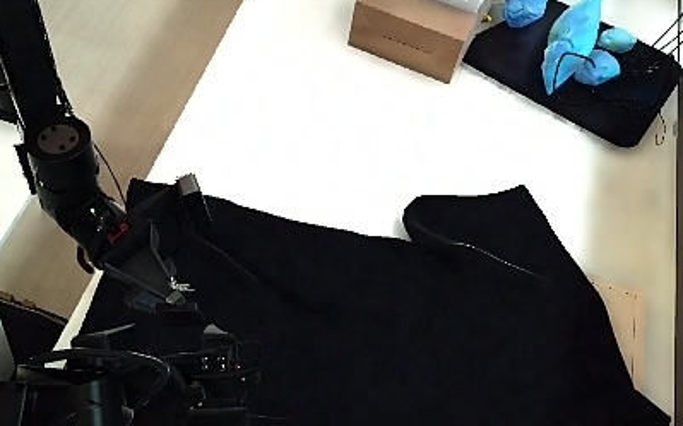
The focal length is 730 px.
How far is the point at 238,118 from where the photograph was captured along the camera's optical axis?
106.5cm

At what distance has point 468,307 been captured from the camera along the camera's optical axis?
36.80 inches

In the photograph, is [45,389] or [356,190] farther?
[356,190]

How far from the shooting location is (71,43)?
2.131 metres

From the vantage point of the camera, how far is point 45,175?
66.6 centimetres

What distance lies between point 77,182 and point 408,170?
0.506m

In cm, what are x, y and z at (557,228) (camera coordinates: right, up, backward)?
(28.9, -2.1, -102.8)

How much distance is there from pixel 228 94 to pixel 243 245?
27.5 centimetres

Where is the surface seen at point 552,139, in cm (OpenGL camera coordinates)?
(30.8, 10.9, -112.1)

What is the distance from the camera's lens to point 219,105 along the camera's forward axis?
107.5cm

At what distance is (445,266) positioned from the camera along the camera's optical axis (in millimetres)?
962

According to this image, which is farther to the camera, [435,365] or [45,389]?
[435,365]

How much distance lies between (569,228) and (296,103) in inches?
16.62

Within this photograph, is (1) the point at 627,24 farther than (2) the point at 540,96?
Yes

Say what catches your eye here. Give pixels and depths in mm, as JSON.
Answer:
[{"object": "brown container", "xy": [380, 19], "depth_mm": 1114}]

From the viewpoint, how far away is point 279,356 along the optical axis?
86.2 cm

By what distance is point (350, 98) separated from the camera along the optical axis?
3.663 ft

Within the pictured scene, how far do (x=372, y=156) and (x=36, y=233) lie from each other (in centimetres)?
106.7
